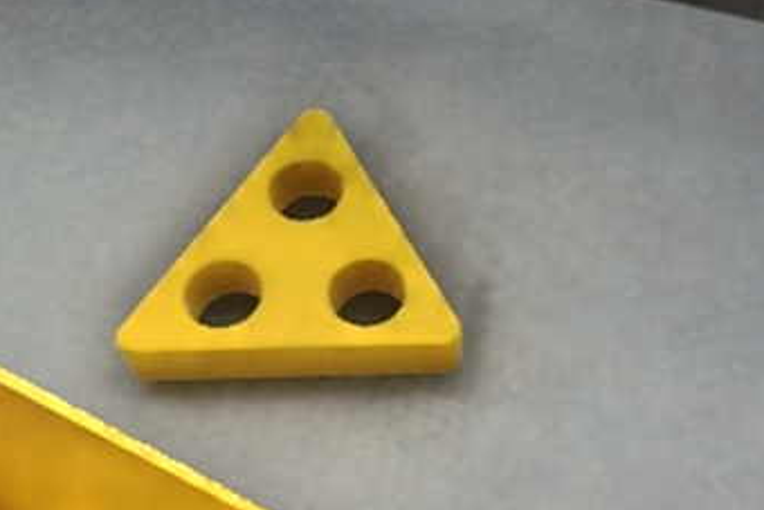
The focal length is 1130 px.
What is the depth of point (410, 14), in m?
0.213
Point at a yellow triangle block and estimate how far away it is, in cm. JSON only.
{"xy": [153, 338], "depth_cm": 16.9}
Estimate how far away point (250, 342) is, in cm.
16.8
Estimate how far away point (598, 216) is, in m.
0.192
